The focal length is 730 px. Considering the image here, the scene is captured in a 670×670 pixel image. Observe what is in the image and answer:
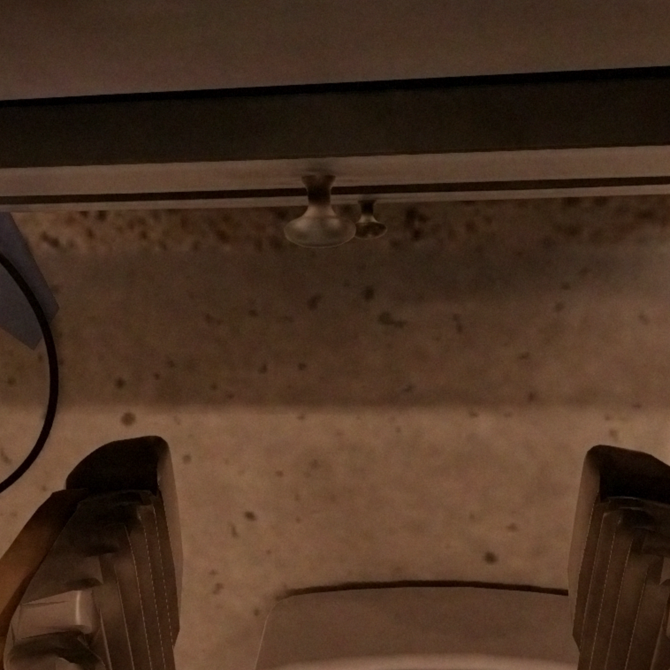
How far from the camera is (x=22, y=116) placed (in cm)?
22.2

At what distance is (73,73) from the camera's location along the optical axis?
10.0cm

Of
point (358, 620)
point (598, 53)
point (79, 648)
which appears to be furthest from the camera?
point (358, 620)

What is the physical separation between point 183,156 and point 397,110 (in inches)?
2.56

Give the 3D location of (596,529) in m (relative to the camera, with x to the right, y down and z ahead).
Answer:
(0.036, 0.027, 0.101)

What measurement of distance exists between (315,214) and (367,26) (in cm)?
20.6

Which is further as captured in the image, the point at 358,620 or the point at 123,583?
the point at 358,620

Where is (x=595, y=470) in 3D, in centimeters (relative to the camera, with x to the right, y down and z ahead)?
(3.8, 2.0, 10.6)

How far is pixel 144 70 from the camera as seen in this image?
0.099 m

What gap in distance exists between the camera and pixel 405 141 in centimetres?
21.2

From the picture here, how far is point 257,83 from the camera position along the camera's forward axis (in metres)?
0.110

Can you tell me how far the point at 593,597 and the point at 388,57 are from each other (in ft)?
0.257

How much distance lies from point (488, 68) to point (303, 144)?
11.7 centimetres

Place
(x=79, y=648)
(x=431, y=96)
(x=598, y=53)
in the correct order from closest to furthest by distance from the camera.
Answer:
(x=79, y=648) → (x=598, y=53) → (x=431, y=96)

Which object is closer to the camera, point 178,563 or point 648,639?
point 648,639

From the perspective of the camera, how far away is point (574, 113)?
8.13 inches

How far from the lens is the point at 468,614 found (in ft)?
2.076

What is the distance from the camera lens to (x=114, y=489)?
98 mm

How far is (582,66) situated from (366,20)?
42mm

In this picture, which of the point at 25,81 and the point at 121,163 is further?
the point at 121,163

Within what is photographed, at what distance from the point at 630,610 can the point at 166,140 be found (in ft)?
0.598

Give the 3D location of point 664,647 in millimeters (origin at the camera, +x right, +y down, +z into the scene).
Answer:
(34, 32, 75)

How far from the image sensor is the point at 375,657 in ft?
1.908
